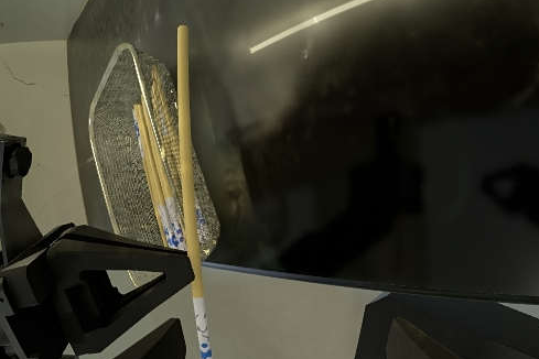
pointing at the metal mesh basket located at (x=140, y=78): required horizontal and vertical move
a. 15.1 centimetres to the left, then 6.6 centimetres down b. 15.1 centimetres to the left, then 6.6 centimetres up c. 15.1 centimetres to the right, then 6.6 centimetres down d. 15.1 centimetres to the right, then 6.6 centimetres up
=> b. 15.1 centimetres to the left, then 6.6 centimetres up
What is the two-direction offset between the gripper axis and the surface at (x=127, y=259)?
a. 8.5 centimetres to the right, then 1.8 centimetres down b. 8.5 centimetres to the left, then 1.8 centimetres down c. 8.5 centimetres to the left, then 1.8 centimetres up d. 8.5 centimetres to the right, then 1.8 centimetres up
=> b. 8.5 centimetres to the left, then 1.8 centimetres down
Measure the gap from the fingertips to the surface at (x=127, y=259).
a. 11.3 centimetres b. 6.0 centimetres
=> a. 11.3 centimetres
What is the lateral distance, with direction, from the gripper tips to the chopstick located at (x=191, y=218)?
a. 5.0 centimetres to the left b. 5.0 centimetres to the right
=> a. 5.0 centimetres to the left
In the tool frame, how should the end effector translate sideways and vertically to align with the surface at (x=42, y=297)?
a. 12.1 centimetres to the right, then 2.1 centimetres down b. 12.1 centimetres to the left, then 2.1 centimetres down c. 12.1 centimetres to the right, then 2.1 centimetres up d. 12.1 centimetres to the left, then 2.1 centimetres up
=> b. 12.1 centimetres to the left, then 2.1 centimetres down
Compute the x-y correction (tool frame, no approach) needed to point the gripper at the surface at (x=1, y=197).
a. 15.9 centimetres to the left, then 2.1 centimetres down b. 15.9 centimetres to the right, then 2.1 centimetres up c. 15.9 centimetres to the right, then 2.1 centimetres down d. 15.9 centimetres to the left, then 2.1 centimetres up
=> d. 15.9 centimetres to the left, then 2.1 centimetres up
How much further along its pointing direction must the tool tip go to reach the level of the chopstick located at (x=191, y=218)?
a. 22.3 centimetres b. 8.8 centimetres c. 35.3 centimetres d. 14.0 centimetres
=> b. 8.8 centimetres
